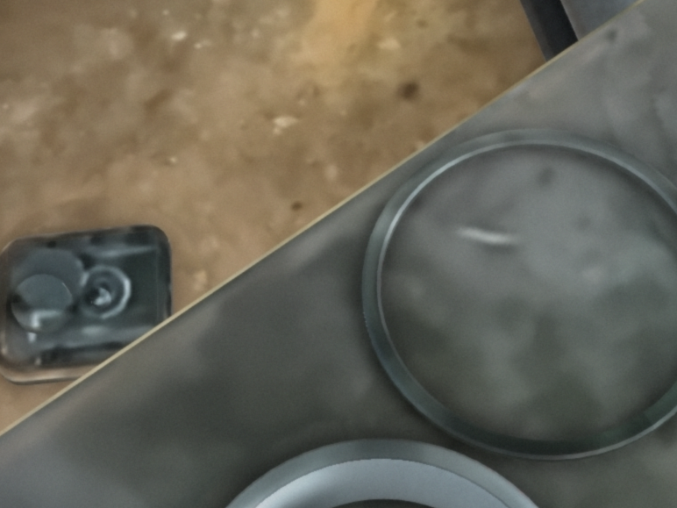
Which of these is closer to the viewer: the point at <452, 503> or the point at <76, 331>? The point at <452, 503>
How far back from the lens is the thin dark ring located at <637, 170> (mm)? About 260 mm
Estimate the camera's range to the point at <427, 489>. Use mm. About 230 mm
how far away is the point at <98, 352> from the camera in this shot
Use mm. About 1011 mm
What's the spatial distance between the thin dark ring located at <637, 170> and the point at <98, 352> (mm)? About 802 mm
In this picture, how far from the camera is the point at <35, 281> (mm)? About 1025 mm
